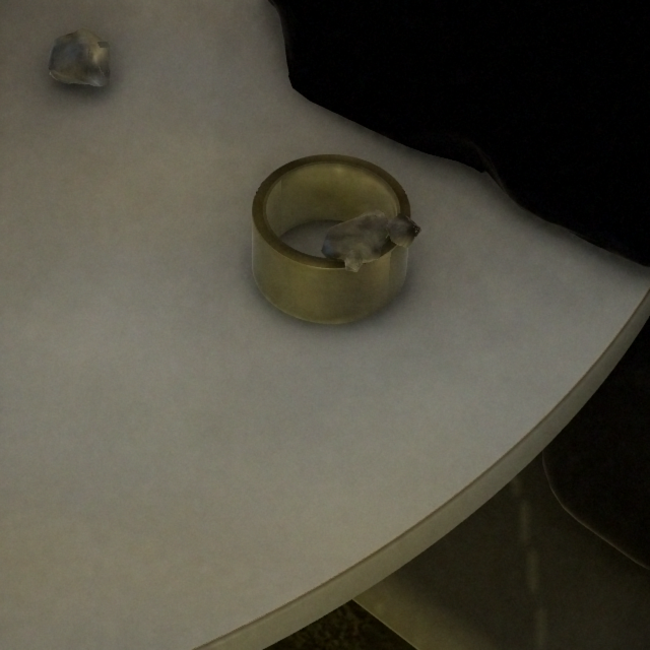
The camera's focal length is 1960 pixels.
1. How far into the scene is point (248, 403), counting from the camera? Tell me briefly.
Around 44 inches.
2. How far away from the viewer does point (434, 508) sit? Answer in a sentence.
Its depth is about 42 inches.
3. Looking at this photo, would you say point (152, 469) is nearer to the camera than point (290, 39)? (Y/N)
Y.
